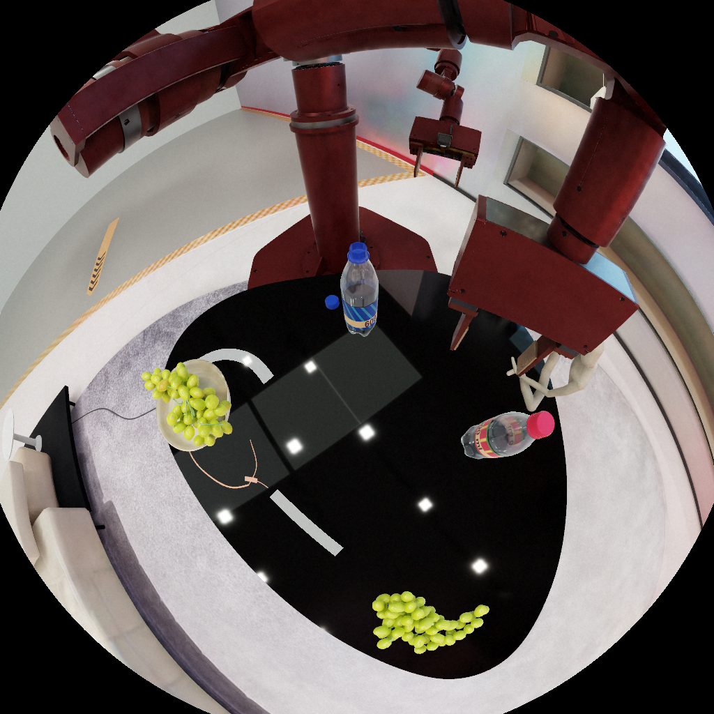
the red cap cola bottle at (506, 437) or the surface at (203, 237) farther away = The surface at (203, 237)
farther item, the beige figurine at (576, 375) vs the surface at (204, 266) = The surface at (204, 266)
the surface at (194, 529) distance from viewpoint = 0.701 meters
3D distance between the red cap cola bottle at (506, 437) and the beige figurine at (576, 375) = 0.210 meters
sensor-to-surface at (368, 165) distance = 1.495 meters
estimated depth of the surface at (476, 286) = 0.177 meters
